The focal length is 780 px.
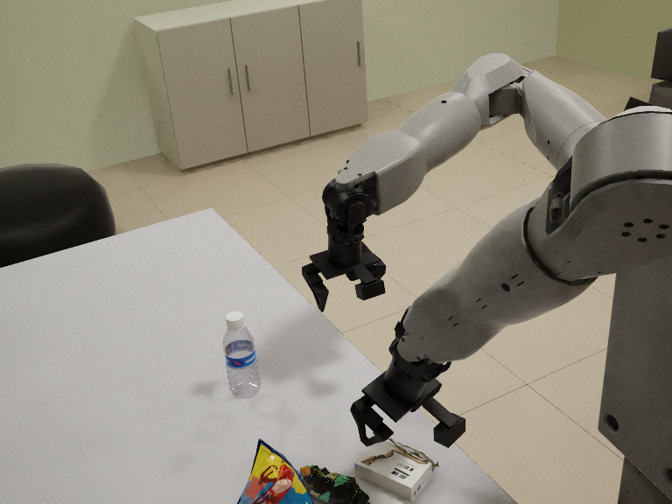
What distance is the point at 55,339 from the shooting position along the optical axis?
1.616m

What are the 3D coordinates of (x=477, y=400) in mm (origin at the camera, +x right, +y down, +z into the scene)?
(454, 476, 2504)

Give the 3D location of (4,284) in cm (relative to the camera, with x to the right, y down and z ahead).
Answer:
(-77.9, 7.7, 183.5)

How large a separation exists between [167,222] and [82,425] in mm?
792

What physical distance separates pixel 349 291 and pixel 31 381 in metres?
1.759

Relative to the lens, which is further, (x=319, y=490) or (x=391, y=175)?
(x=391, y=175)

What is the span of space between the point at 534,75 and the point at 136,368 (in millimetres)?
930

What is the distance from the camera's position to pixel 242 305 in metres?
1.680

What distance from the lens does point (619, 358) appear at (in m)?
1.074

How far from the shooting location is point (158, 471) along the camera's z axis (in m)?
1.262

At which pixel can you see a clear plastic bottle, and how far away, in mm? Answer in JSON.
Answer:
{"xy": [241, 381], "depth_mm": 1378}

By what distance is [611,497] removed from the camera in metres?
2.118

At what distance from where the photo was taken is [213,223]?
2042mm

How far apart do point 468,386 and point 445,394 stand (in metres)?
0.086

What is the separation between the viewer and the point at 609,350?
1091 millimetres

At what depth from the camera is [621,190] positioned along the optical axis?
594 mm

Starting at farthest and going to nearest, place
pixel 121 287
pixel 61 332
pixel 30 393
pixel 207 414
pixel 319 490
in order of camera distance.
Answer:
pixel 121 287 → pixel 61 332 → pixel 30 393 → pixel 207 414 → pixel 319 490

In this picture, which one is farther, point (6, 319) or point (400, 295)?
point (400, 295)
